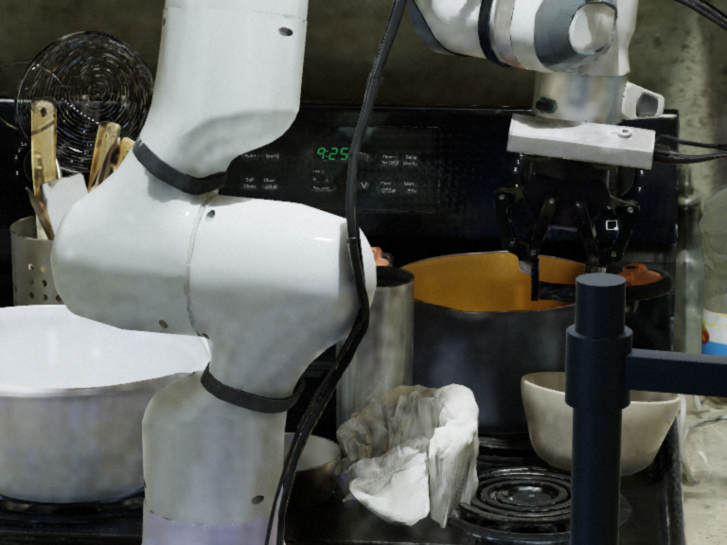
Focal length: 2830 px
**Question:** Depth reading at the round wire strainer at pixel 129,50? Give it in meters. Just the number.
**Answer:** 2.96

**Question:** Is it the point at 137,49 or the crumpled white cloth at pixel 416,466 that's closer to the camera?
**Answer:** crumpled white cloth at pixel 416,466

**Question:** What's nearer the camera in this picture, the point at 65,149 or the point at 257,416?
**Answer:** point at 257,416

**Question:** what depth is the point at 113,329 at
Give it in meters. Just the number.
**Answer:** 2.81

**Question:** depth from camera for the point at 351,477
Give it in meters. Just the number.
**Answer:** 2.67

